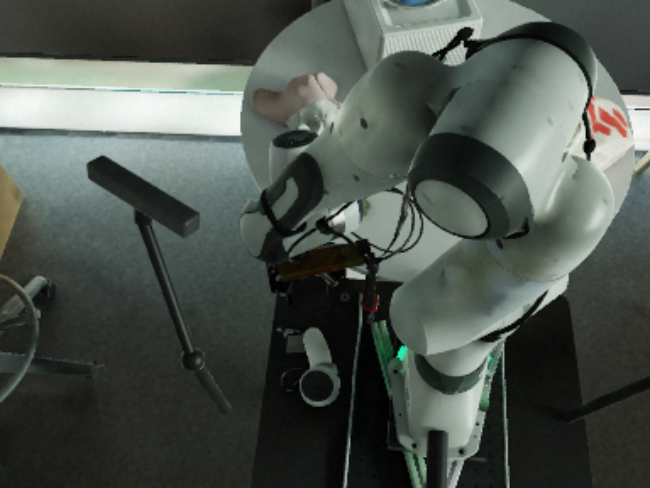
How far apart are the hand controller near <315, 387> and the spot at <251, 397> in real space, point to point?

Approximately 2.9 feet.

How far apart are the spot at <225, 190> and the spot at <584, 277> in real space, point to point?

Approximately 4.5 feet.

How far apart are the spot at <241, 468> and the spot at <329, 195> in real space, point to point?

Approximately 4.5 feet.

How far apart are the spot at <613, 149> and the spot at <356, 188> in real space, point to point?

Approximately 3.3 feet.

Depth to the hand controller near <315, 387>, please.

Approximately 3.7 feet.

